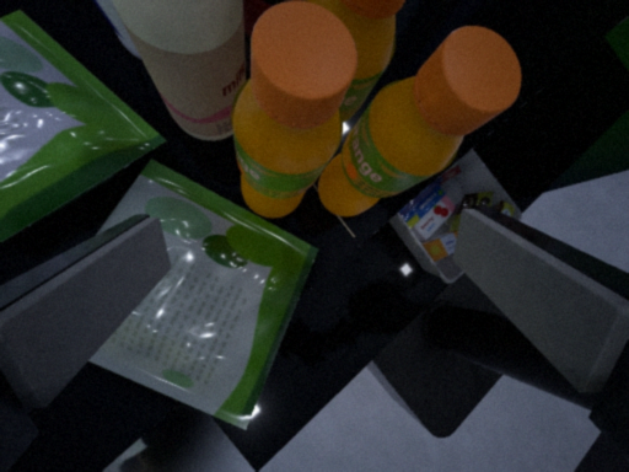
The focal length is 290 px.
From the camera's point of view, which is nearer: the point at column 280, row 258 or the orange juice bottle near column 409, row 157? When the point at column 280, row 258 and the orange juice bottle near column 409, row 157 are compared by distance to the camera, the closer is the orange juice bottle near column 409, row 157.
Could you estimate how far the point at column 393, row 167 is from the camera? Roughly is fine. The point at column 393, row 167 sits 13 centimeters from the camera.
quick check: the point at column 409, row 123 or the point at column 503, row 192 closer to cam? Between the point at column 503, row 192 and the point at column 409, row 123, the nearer to the camera turns out to be the point at column 409, row 123.
For this image, determine the depth of the point at column 11, row 89. Roughly is fine. The point at column 11, row 89 sits 16 centimeters from the camera.
Please tell me the depth of the point at column 173, row 62 as seen from the camera. Roughly is fine. The distance between the lens and the point at column 173, row 62 is 14 centimeters.
is the point at column 308, row 132 further away than 5 centimeters from cam
Write 1 for yes and 0 for no. 1
Measure how far the point at column 393, row 167 and the point at column 11, row 89 are from each other. Roughly is fine. As the crow flies, the point at column 393, row 167 to the point at column 11, row 89 is 21 centimeters.
